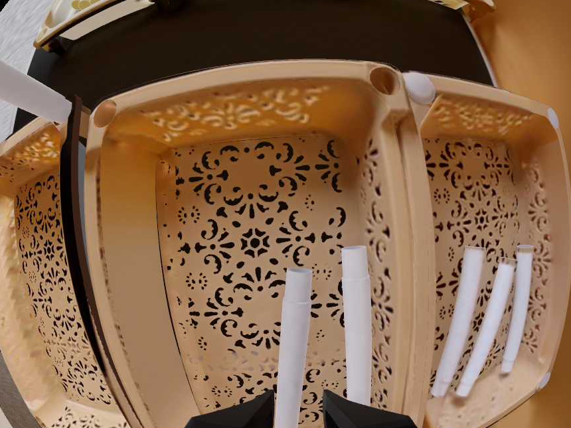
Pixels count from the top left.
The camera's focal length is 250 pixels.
[request] Which is nearer in depth, the beige tray at (112, 169) or the white tube at (479, 345)?
[reply] The beige tray
[request] Which is nearer in depth, the surface at (389, 125) or the surface at (368, 311)?
[reply] The surface at (389, 125)
[request] How far does the surface at (210, 277) lie from the point of view of this shot? Give it in cm.
[reply] Roughly 16.4 cm
[request] If I'm looking through this camera, how far away is the surface at (303, 174)? Give it in cm.
[reply] Roughly 16.7 cm
